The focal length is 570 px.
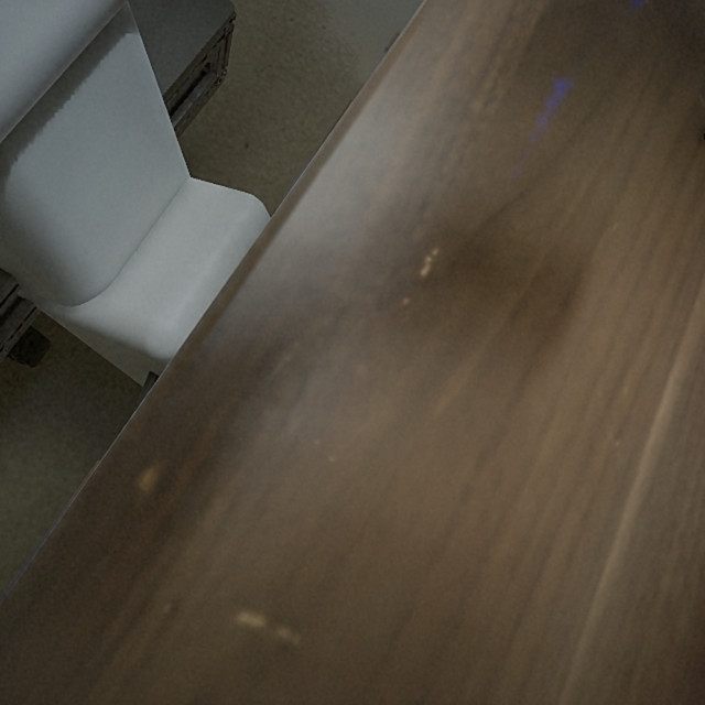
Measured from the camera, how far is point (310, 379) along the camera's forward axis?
0.120 metres

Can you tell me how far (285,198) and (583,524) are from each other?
0.103 metres

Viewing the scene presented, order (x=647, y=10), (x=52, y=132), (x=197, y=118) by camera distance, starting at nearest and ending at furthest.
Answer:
(x=647, y=10) < (x=52, y=132) < (x=197, y=118)

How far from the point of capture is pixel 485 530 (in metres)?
0.126

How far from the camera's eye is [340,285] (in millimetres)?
126

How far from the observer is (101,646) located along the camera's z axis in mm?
98

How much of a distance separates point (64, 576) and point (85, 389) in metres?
0.887

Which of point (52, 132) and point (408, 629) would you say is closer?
point (408, 629)

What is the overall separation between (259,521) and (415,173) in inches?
3.48

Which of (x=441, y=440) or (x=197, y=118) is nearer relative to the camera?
(x=441, y=440)

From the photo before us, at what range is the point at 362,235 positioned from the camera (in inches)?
5.14

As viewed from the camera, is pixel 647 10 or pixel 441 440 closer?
pixel 441 440

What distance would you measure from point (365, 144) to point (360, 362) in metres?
0.053

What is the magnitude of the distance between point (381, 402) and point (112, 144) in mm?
429

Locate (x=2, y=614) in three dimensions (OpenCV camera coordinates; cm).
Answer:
(-5.9, 4.4, 9.5)

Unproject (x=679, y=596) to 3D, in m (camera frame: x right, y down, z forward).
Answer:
(0.080, 0.060, 0.139)

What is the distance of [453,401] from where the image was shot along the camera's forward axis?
0.129m

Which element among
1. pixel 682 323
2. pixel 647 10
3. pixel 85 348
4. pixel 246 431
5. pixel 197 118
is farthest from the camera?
pixel 197 118

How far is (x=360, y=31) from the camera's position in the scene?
3.975 ft

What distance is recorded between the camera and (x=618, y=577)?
13.4cm

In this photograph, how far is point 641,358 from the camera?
150 millimetres

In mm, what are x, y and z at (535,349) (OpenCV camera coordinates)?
(45, -1, 139)
